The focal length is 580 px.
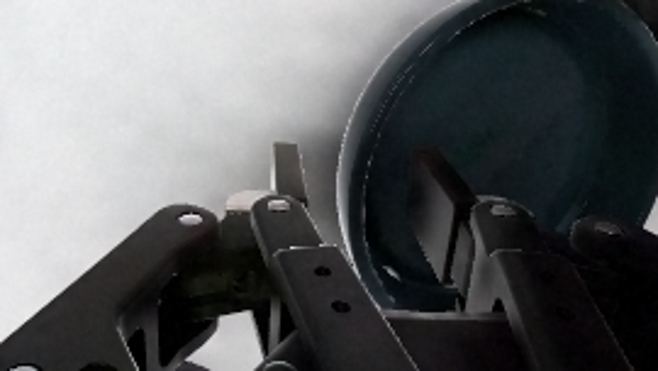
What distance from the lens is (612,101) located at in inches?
9.20

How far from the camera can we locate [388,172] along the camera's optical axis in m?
0.21

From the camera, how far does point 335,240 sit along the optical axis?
0.22 metres

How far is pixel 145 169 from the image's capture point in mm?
174

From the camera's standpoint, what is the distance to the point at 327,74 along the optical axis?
187mm

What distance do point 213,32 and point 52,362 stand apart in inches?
4.43

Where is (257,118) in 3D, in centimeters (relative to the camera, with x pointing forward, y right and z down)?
(18.3, -2.4, -2.2)

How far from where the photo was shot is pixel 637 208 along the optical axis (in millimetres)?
240

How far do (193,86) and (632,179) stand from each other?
171mm

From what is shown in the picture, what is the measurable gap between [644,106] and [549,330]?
6.60 inches

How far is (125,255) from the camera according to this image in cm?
10.1

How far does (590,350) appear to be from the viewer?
85 millimetres

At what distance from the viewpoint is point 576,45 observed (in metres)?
0.22

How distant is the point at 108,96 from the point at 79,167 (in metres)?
0.02

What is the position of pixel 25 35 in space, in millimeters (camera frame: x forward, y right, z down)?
(144, -83, -41)

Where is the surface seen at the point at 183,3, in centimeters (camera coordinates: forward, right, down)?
(15.8, -4.2, -5.3)
